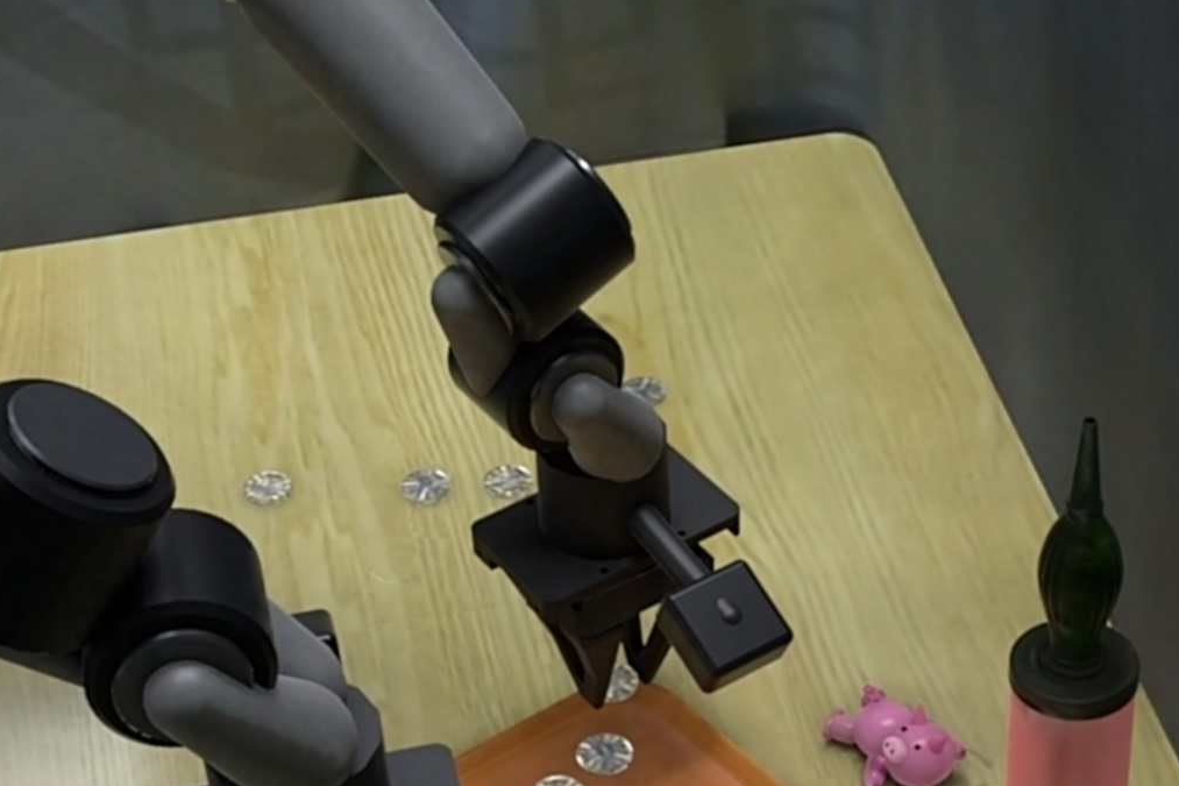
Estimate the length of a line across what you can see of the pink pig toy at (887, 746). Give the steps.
True size ≈ 3.8 cm
Endpoints: (864, 770), (924, 710)
Apparent size = √((924 − 864)² + (770 − 710)²) = 85 px
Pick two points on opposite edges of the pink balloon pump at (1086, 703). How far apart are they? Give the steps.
True size ≈ 4.8 cm
Endpoints: (1009, 696), (1134, 708)
Apparent size = √((1134 − 1009)² + (708 − 696)²) = 126 px
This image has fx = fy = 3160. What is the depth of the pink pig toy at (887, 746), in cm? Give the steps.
Distance = focal length × true size ÷ apparent size = 3160 × 3.8 ÷ 85 = 141.3 cm
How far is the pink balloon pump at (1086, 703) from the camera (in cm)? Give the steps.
Distance = focal length × true size ÷ apparent size = 3160 × 4.8 ÷ 126 = 120.4 cm
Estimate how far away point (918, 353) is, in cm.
165.7
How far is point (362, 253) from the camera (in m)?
1.75
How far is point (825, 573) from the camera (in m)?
1.52
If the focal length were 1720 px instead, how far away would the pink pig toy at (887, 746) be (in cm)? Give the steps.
Distance = focal length × true size ÷ apparent size = 1720 × 3.8 ÷ 85 = 76.9 cm
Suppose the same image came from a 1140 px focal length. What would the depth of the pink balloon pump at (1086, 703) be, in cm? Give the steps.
Distance = focal length × true size ÷ apparent size = 1140 × 4.8 ÷ 126 = 43.4 cm
